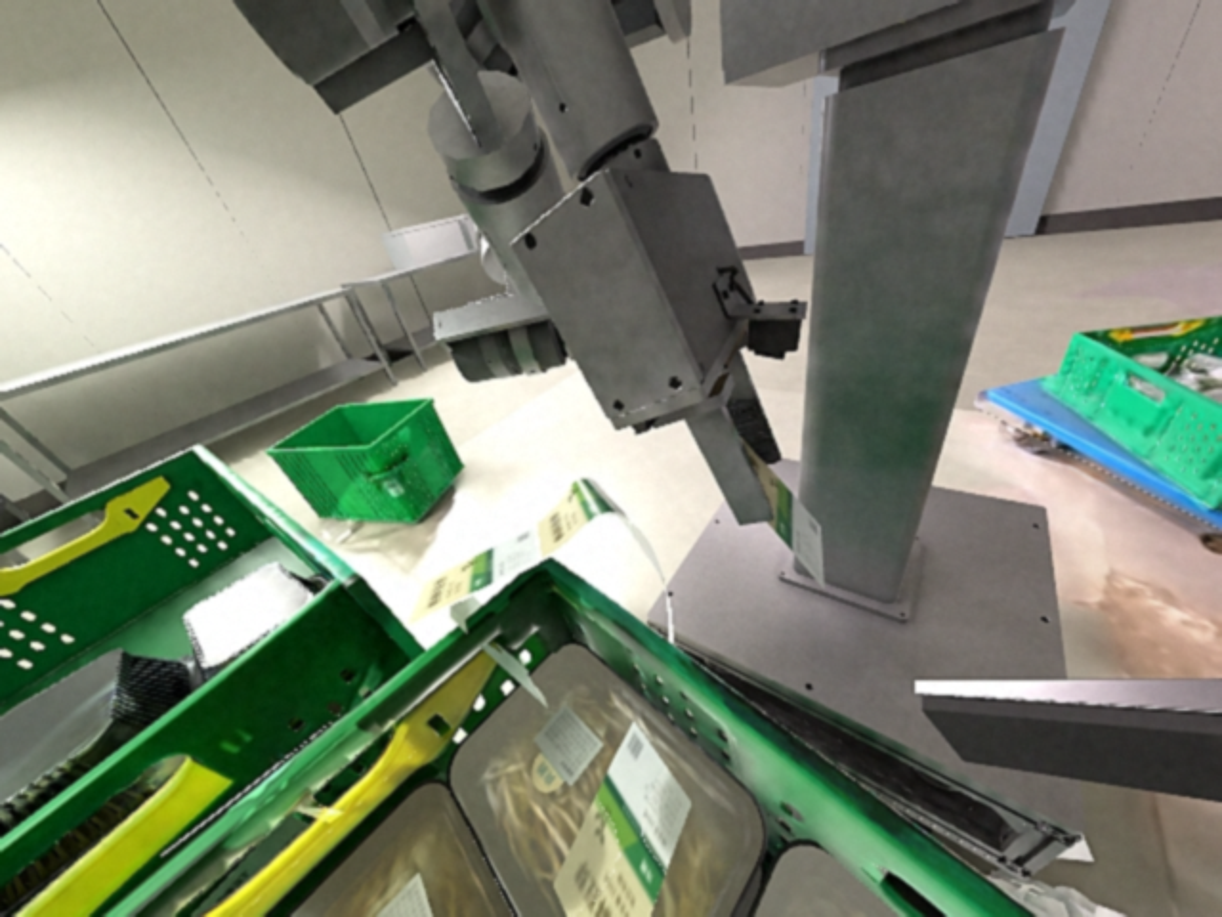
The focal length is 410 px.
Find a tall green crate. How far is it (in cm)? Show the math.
Position in the image: (411, 447)
Edges: (309, 504), (442, 422)
Span in pixels = √((442 − 309)² + (504 − 422)²) = 156 px
Actual span ≈ 72.1 cm
Distance from the camera = focal length × actual span ÷ span in pixels = 410 × 72.1 ÷ 156 = 189.5 cm
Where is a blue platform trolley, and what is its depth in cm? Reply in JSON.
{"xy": [1030, 402], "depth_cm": 136.3}
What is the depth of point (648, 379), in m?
0.157
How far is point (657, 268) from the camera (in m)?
0.143
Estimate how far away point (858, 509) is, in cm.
55.5
